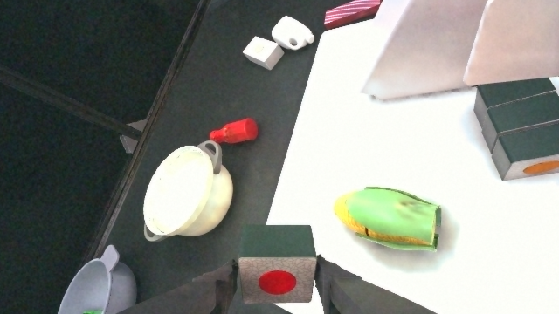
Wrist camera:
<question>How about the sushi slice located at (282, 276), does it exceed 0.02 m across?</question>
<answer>yes</answer>
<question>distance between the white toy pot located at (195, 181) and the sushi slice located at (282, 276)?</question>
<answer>approximately 0.291 m</answer>
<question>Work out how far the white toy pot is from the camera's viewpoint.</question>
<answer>approximately 0.374 m</answer>
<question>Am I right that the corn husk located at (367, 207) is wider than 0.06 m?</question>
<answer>no</answer>
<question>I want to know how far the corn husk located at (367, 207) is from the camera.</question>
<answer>approximately 0.183 m</answer>
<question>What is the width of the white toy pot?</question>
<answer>approximately 0.125 m</answer>
